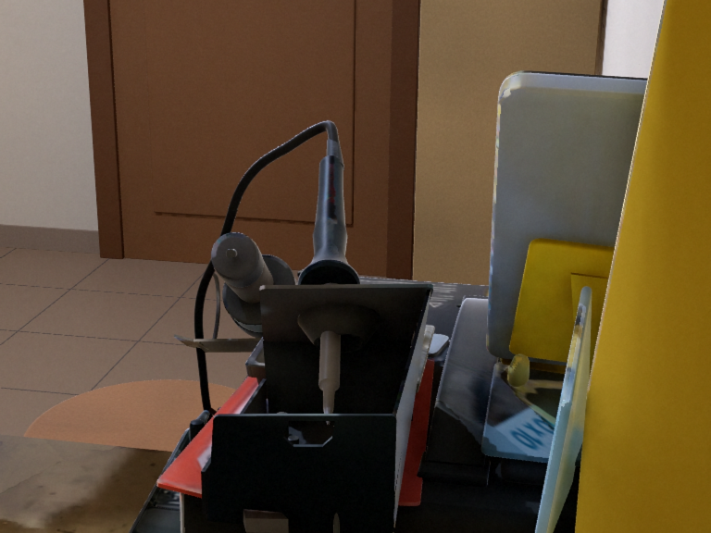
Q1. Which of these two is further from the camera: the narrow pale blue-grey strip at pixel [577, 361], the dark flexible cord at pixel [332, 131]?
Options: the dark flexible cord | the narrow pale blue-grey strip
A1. the dark flexible cord

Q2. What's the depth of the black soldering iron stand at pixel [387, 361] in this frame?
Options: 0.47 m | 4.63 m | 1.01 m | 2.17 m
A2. 0.47 m

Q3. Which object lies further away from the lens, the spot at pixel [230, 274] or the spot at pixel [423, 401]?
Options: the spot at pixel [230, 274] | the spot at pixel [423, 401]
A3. the spot at pixel [230, 274]

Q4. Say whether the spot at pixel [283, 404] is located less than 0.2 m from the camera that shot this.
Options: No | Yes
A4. No

